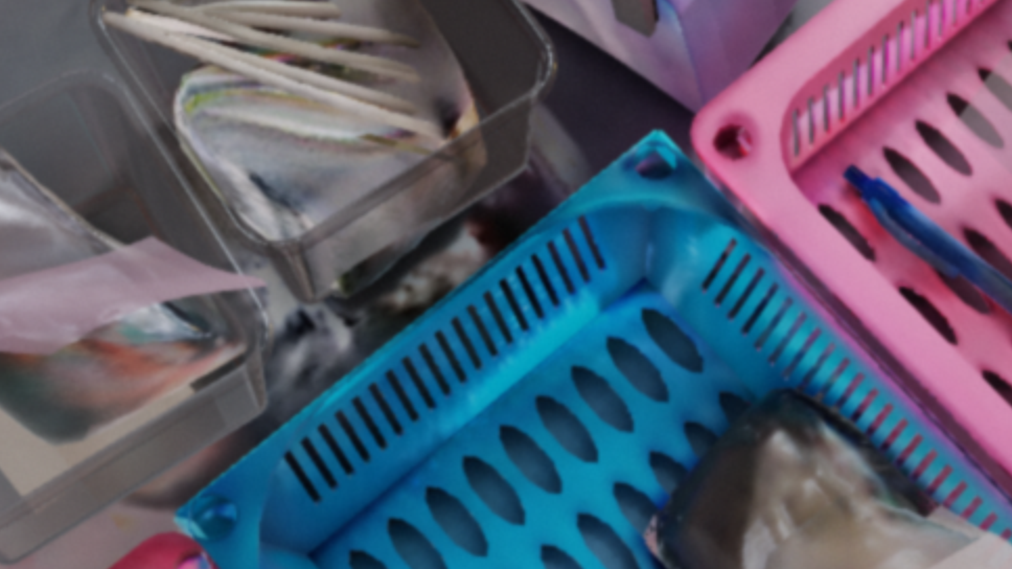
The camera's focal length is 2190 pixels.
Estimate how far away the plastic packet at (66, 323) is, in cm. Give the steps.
Real span ≈ 6.6 cm
Opposite edges: (16, 422), (110, 238)
Span in the image = √((110 - 16)² + (422 - 238)²) = 207 px
Distance = focal length × real span / span in the image = 2190 × 6.6 / 207 = 69.8 cm
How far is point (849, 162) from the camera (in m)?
0.765
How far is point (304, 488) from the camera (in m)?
0.689
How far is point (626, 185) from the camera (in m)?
0.711
